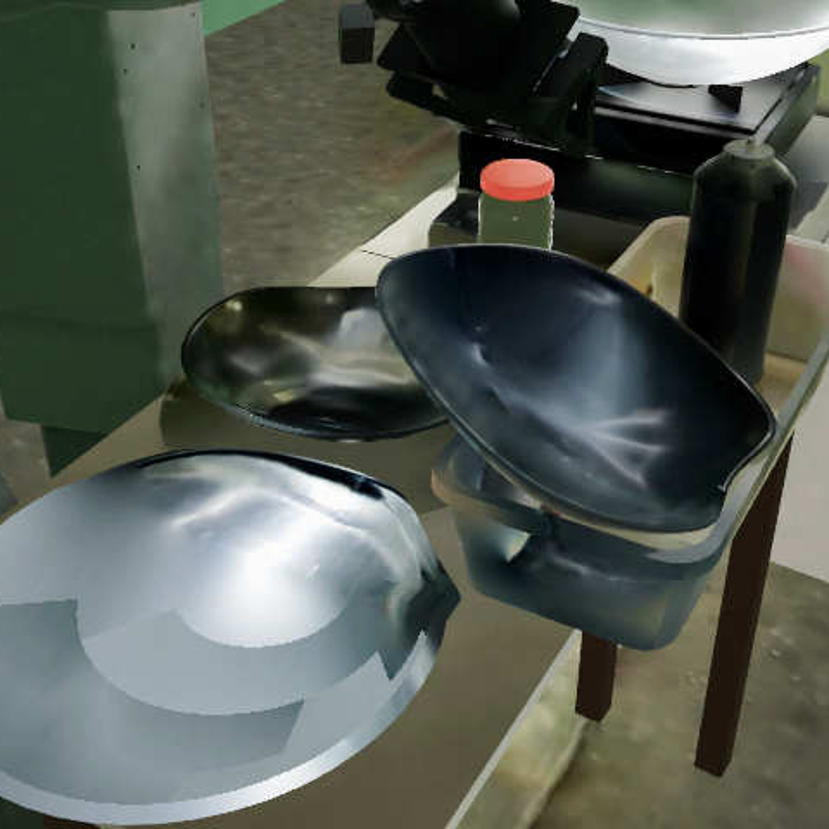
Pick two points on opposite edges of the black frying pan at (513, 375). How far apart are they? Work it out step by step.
Actual size ≈ 24.4 cm
Opposite edges: (388, 261), (728, 490)
Size in the image = √((728 - 388)² + (490 - 261)²) = 410 px
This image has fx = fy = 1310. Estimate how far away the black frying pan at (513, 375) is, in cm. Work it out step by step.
Depth = focal length × actual size / size in the image = 1310 × 24.4 / 410 = 78.0 cm
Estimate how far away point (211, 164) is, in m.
1.15
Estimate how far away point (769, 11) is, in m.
1.30
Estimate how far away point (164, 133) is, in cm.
104.1
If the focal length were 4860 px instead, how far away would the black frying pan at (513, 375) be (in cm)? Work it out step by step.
Depth = focal length × actual size / size in the image = 4860 × 24.4 / 410 = 289.2 cm
